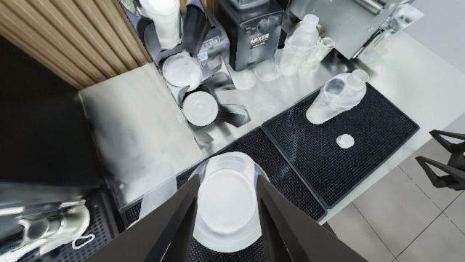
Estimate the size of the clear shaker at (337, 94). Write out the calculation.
True size ≈ 18.0 cm
Edge pixels: (306, 110), (368, 79)
Apparent size = √((368 − 306)² + (110 − 79)²) = 69 px
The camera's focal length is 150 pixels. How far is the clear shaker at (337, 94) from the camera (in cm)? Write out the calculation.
Distance from the camera = focal length × true size / apparent size = 150 × 18.0 / 69 = 39.1 cm
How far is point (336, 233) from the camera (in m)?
1.171
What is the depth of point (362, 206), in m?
1.252
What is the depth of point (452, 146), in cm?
39.3
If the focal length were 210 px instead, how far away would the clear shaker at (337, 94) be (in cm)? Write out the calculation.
Distance from the camera = focal length × true size / apparent size = 210 × 18.0 / 69 = 54.8 cm
